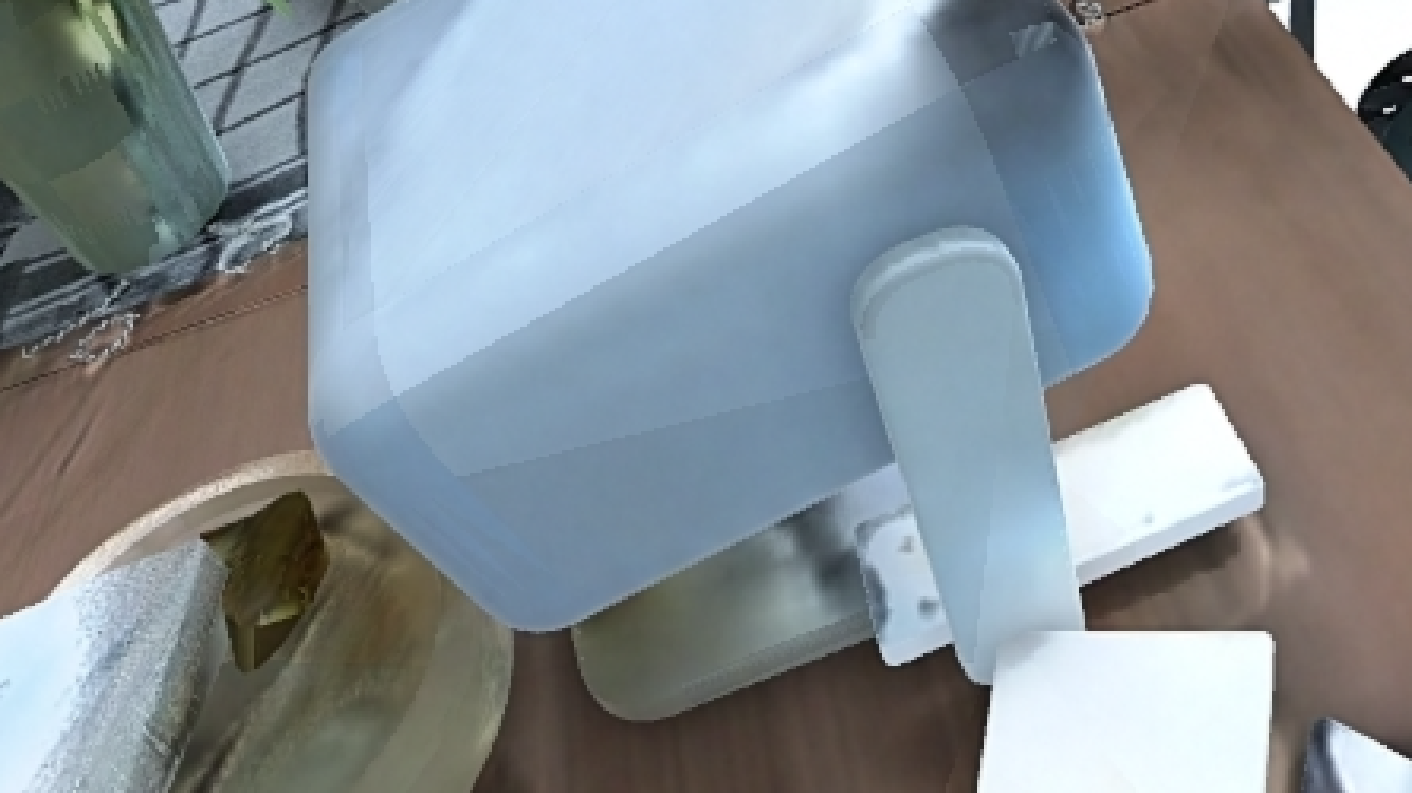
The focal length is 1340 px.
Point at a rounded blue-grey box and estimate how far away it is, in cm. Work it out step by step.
Position in the image: (617, 344)
Edges: (387, 522), (1104, 101)
Size in the image = √((1104 - 387)² + (522 - 101)²) = 831 px
Actual size ≈ 16.9 cm
Depth = focal length × actual size / size in the image = 1340 × 16.9 / 831 = 27.3 cm
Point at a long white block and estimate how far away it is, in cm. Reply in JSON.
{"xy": [1121, 467], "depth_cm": 38.1}
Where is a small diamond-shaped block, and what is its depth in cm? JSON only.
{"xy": [1365, 788], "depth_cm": 31.3}
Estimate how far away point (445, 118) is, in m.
0.318
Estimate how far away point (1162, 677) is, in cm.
33.1
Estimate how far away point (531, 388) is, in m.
0.270
